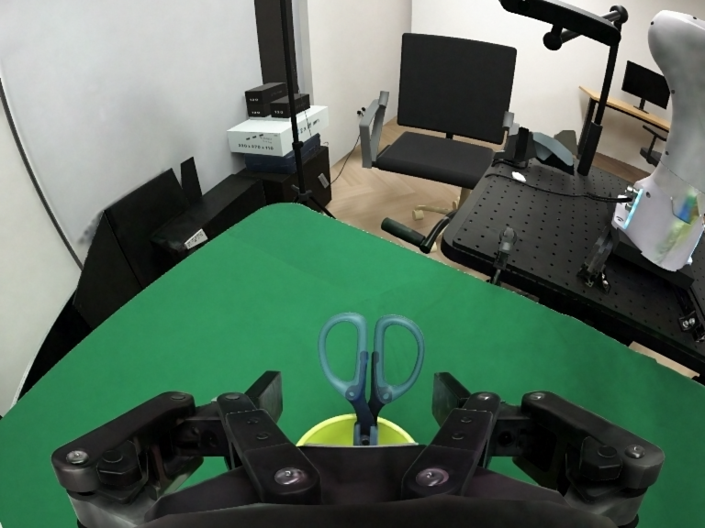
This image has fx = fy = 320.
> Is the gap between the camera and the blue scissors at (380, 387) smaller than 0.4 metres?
yes
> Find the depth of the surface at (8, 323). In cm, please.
60 centimetres
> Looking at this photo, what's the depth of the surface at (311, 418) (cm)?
28 centimetres
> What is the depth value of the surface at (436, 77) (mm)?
1379 millimetres
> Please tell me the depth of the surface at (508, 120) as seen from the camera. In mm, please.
1141 millimetres
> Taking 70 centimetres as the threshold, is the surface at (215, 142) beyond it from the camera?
yes
